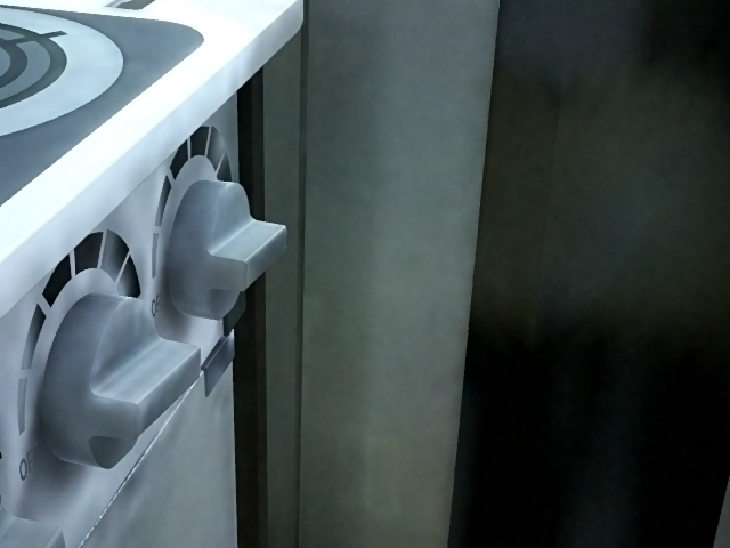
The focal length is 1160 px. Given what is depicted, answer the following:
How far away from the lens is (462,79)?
0.71 m

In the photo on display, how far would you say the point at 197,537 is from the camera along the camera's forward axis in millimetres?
380

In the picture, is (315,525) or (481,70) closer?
(481,70)

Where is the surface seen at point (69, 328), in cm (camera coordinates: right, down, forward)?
(-6.4, 1.2, 24.8)

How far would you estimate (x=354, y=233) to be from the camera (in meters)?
0.78

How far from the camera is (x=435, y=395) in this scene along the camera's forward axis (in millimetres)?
823

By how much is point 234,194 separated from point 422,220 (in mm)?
447

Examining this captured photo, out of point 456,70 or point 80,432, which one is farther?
point 456,70

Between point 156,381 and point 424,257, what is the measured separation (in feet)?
1.74

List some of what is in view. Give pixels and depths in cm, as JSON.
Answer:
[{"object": "stove knob", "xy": [92, 396], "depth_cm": 24.3}]

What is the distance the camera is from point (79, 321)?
250 mm

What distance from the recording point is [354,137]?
74.5 cm

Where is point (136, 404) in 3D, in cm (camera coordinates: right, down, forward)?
(-4.8, 2.7, 24.1)

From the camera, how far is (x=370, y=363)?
82.1 cm

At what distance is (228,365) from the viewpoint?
0.39 m

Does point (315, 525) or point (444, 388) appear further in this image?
point (315, 525)

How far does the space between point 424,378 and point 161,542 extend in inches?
19.00

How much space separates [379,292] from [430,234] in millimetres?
58
